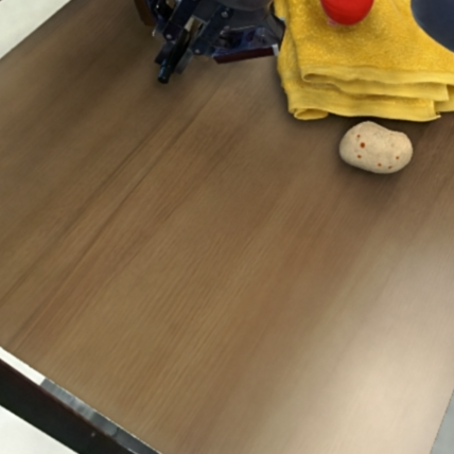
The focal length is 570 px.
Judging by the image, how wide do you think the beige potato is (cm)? 3.8 cm
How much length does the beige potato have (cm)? Approximately 5.9 cm.
